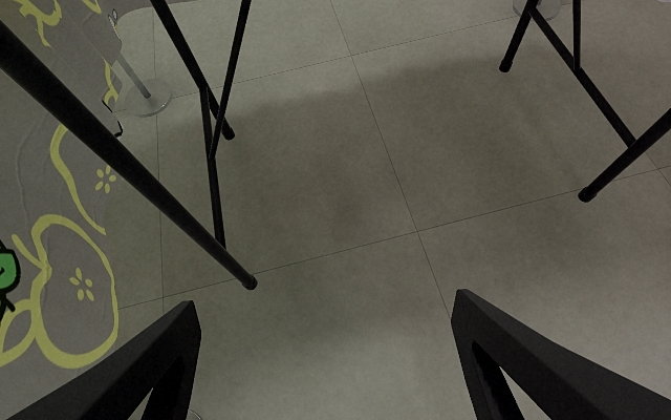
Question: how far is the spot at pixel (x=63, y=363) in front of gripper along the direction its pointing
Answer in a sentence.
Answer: I'd say 0.205m.

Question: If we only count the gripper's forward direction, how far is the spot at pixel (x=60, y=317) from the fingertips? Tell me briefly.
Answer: 0.230m along the approach axis.

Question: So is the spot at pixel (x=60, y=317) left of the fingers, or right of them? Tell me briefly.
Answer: Easy: left.

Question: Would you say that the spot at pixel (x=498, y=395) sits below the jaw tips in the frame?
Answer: Yes.

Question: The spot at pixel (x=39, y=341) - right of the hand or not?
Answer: No

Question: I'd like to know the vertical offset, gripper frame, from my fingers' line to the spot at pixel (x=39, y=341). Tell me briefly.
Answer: Looks like 0.222m down.

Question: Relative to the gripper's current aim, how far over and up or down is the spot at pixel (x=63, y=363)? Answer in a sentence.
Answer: Adjust 0.282m to the left and 0.265m down.

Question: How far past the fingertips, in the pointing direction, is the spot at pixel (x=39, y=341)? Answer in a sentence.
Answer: It's 0.197m.

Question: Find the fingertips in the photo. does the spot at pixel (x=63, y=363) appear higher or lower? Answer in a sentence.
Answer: In the photo, the spot at pixel (x=63, y=363) appears lower than the fingertips.

